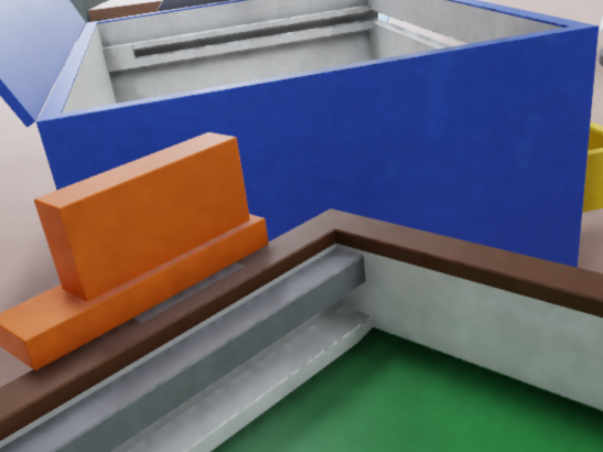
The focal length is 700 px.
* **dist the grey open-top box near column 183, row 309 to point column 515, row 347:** 57 mm
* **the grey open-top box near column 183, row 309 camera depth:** 115 mm
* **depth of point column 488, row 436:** 112 mm
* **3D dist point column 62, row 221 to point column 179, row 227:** 22 mm
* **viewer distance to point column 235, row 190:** 127 mm
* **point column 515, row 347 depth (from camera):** 118 mm
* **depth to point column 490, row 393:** 122 mm
